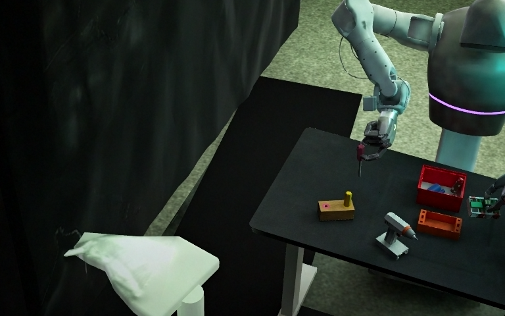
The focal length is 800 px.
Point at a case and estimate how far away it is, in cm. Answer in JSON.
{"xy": [452, 232], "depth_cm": 264.9}
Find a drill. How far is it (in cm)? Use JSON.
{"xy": [390, 247], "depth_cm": 260.1}
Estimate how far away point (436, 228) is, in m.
2.663
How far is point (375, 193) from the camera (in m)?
2.837
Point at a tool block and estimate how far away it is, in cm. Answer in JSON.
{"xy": [343, 212], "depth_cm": 269.7}
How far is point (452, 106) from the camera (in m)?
2.749
